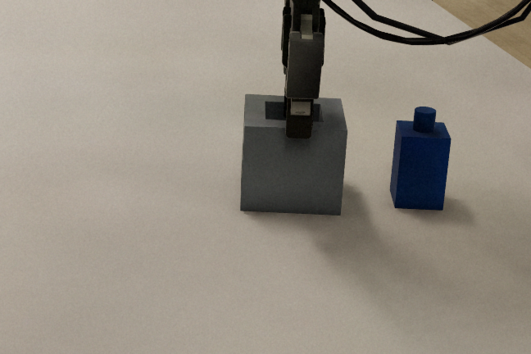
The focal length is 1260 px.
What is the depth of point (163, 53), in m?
1.570
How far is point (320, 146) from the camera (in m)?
1.104
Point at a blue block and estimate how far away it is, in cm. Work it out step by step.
Position in the image: (410, 150)
Endpoints: (416, 208), (426, 106)
Size in pixels = sqrt((426 - 416)**2 + (208 - 106)**2) = 102 px
Physical size ~ 9.3 cm
Distance = focal length * physical size / size in pixels = 1260 * 9.3 / 102 = 114.9 cm
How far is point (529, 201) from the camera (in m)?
1.185
